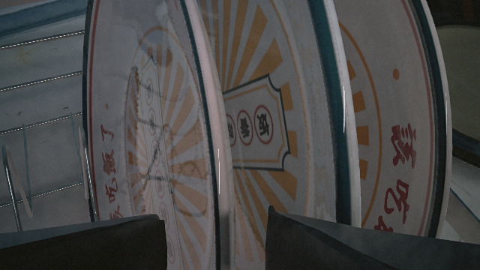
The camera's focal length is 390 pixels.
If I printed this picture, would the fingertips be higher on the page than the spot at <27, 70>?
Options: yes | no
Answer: no
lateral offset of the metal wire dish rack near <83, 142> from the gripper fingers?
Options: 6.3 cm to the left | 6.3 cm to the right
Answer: 6.3 cm to the left
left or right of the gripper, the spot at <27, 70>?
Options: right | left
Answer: left
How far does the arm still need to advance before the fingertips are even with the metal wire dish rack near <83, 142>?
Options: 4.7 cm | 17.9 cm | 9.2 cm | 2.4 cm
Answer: 9.2 cm
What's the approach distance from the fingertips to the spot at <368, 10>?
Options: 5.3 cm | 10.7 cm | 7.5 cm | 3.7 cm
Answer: 5.3 cm
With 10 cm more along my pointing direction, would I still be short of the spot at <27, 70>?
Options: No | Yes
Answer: Yes
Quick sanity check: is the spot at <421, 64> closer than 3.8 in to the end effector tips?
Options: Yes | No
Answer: Yes
